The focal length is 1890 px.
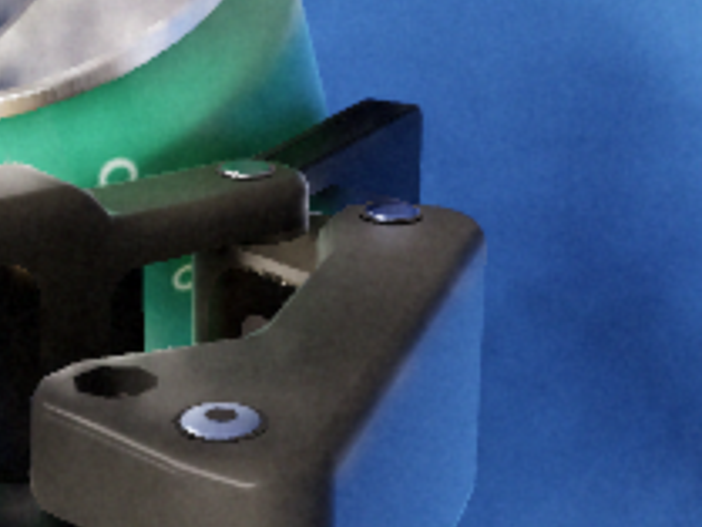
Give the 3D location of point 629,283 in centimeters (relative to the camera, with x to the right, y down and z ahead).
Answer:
(4.5, 0.3, 30.8)

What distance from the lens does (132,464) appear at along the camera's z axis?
122 millimetres

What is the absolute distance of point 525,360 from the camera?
0.988 feet

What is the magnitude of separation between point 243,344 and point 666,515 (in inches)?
5.88

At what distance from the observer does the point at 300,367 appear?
0.13 metres

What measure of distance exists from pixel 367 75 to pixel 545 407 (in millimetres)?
95

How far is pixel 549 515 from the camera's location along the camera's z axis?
0.913 feet

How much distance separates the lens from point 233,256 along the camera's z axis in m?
0.18

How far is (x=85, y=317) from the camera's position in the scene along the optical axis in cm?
16.4

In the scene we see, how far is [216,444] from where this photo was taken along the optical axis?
121mm

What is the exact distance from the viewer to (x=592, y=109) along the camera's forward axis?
1.120 feet

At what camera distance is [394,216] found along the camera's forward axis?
0.542 feet

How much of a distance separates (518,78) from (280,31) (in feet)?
0.53

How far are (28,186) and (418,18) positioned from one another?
22.0cm

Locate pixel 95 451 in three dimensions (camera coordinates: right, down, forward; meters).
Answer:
(-0.017, 0.012, 0.124)

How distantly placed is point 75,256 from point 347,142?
0.05m

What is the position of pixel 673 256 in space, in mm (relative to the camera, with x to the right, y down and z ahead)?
(53, -1, 310)
